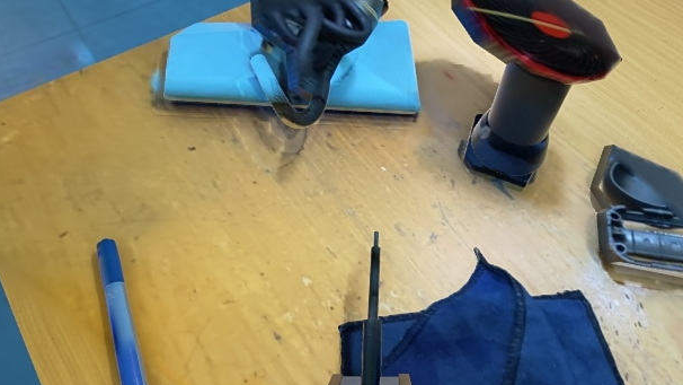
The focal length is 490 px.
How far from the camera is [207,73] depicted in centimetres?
33.1

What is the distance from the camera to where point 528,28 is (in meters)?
0.231

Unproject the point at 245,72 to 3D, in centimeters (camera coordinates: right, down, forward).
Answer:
(-6.3, -8.1, 33.1)

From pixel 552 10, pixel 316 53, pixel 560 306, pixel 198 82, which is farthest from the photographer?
pixel 198 82

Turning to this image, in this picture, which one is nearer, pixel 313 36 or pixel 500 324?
pixel 500 324

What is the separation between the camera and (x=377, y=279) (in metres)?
0.237

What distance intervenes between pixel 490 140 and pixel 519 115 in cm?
3.1

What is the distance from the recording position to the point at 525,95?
0.248 metres

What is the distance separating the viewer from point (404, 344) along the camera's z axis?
9.88 inches

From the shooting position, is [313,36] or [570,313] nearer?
[570,313]

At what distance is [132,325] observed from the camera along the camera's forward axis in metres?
0.259

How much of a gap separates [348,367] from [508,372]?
0.258 feet

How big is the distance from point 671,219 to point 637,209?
0.019 metres

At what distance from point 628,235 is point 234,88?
25.5 cm

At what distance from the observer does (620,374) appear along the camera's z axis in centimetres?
24.1

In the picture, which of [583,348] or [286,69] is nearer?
[583,348]

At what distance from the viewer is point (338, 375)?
206 mm

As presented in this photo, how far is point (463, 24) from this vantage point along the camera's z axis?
0.266m

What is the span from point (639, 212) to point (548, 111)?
3.31 inches

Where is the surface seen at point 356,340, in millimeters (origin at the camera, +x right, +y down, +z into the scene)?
(9, 74, 254)

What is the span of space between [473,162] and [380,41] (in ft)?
0.374

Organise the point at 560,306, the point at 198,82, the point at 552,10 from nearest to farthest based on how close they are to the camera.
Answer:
the point at 552,10, the point at 560,306, the point at 198,82

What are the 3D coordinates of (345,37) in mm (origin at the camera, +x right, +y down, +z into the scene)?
(3, -97, 300)
